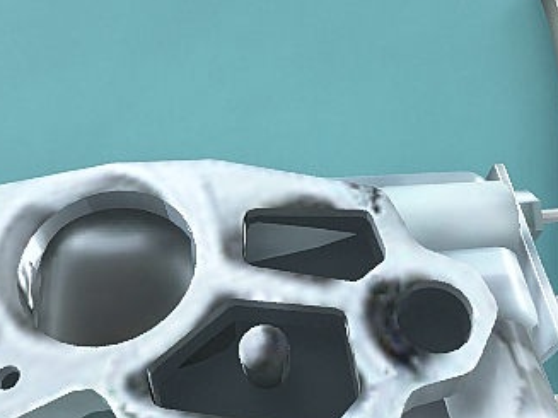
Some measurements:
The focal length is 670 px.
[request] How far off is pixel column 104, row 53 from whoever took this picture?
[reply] roughly 7.0 inches
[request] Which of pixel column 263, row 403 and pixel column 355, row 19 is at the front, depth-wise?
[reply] pixel column 263, row 403
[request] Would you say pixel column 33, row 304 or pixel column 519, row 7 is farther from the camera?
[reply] pixel column 519, row 7
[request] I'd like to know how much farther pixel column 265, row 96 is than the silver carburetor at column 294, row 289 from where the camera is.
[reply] roughly 4.2 inches
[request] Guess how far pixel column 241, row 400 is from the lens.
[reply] roughly 3.1 inches
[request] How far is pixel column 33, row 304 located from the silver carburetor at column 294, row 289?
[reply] roughly 1.3 inches
